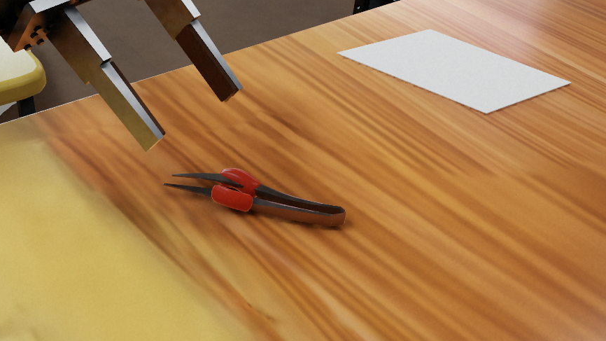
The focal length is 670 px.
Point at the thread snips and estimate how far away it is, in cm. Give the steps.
Location: (285, 204)
Edge pixels: (189, 172), (342, 224)
Size in the image = sqrt((342 - 189)^2 + (224 - 172)^2) = 162 px
Physical size ≈ 9.8 cm
Distance = focal length * physical size / size in the image = 670 * 9.8 / 162 = 40.5 cm
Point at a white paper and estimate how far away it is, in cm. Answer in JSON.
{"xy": [495, 91], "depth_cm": 52.7}
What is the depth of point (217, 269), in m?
0.36
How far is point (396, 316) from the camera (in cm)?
34.3
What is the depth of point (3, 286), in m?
0.34
